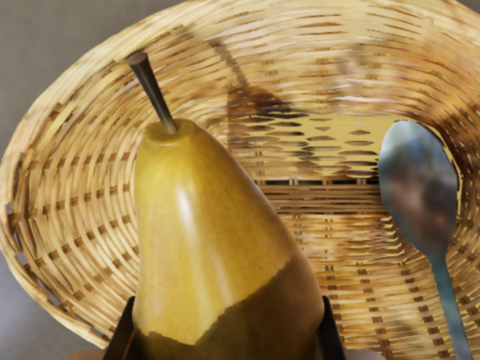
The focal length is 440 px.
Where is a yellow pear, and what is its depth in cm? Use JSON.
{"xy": [216, 236], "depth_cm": 10.9}
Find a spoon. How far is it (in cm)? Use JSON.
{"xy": [409, 177], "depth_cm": 18.1}
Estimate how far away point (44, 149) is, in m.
0.158
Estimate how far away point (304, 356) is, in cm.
13.0
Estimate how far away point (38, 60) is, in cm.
20.8
